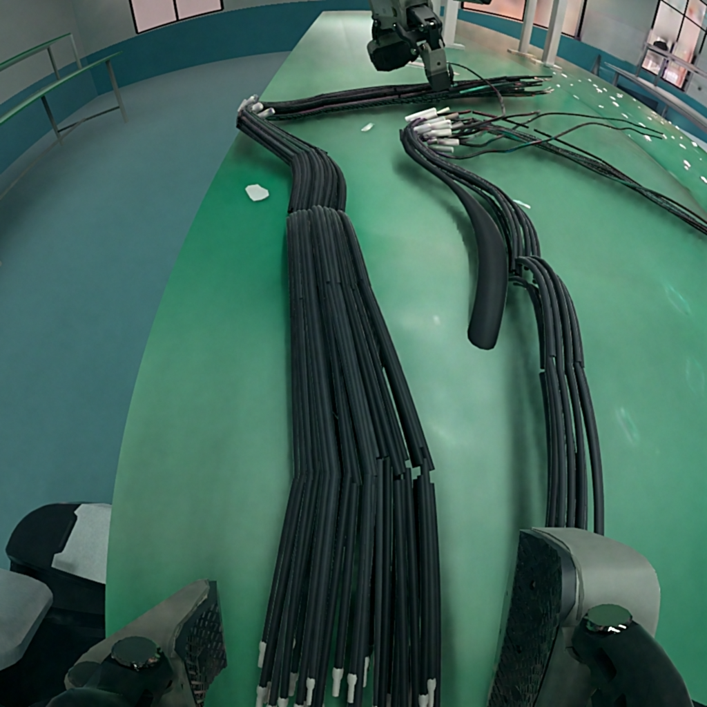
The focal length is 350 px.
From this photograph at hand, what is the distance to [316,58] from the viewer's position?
55.0 cm

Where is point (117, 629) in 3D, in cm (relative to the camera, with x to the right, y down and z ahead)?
(-9.8, 11.4, 9.2)

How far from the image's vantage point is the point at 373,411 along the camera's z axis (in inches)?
4.65

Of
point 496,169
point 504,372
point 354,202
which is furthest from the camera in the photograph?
point 496,169

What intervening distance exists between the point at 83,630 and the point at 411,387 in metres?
0.618

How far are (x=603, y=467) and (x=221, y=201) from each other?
0.958 feet

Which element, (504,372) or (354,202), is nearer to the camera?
(504,372)

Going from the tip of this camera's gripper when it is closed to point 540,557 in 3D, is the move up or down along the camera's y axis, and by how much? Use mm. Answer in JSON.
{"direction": "up", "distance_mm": 28}

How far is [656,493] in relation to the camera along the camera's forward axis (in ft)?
0.393

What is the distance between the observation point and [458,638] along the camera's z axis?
97 mm

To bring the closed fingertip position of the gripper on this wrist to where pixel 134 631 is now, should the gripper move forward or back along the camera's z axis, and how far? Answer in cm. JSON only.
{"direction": "back", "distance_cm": 3.8}

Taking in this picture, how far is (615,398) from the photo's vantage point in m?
0.149

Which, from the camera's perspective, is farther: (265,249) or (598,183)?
(598,183)

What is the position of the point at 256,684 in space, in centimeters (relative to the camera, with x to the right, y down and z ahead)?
(-3.6, 12.2, 8.7)

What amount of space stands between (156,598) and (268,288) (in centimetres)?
16.1

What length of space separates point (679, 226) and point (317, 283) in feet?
1.295

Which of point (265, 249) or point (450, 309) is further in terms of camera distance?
point (265, 249)

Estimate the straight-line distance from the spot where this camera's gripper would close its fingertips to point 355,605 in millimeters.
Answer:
9

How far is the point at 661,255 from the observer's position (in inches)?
8.57

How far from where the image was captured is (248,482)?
0.131m

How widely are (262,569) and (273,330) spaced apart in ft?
0.358

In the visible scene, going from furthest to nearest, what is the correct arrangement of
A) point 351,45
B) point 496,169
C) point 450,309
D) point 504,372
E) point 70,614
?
point 351,45 → point 70,614 → point 496,169 → point 450,309 → point 504,372

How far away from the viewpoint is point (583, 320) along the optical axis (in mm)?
176

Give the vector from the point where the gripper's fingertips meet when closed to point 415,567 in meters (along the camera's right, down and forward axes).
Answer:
(0.016, -0.004, 0.011)

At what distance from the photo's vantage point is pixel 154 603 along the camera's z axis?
101mm

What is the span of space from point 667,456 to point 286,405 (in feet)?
0.649

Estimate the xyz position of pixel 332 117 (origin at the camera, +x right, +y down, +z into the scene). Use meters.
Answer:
(-0.023, -0.257, 0.328)
